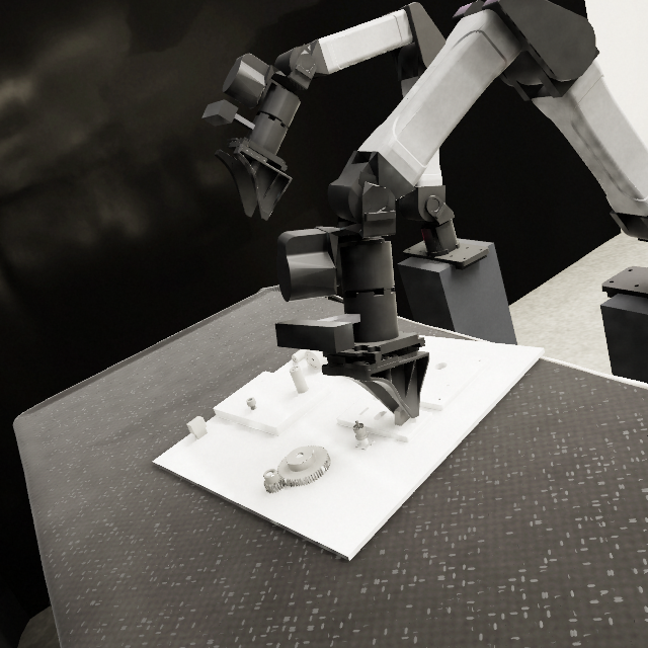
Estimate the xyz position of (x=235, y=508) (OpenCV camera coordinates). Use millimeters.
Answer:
(-101, 210, 711)

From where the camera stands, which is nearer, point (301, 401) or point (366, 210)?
point (366, 210)

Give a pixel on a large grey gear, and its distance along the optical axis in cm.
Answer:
(306, 464), 70.3 cm

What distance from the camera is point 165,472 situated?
83.5cm

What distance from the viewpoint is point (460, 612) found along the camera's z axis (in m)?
0.490

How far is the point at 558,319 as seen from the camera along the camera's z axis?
2522 millimetres

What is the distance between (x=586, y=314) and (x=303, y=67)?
1865mm

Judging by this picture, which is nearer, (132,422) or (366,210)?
(366,210)

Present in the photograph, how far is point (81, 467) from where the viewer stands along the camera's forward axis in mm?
924

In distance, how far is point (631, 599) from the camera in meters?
0.453

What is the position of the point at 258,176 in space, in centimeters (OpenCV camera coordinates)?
(-10.5, -23.8, 101.0)

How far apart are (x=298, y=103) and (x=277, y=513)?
680 mm

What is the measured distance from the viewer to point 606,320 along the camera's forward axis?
0.866 meters

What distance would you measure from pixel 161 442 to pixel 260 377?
0.174 metres

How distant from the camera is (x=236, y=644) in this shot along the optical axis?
53.4cm

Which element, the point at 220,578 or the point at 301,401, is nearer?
the point at 220,578

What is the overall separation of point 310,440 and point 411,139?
377 millimetres

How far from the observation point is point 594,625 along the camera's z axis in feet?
1.459
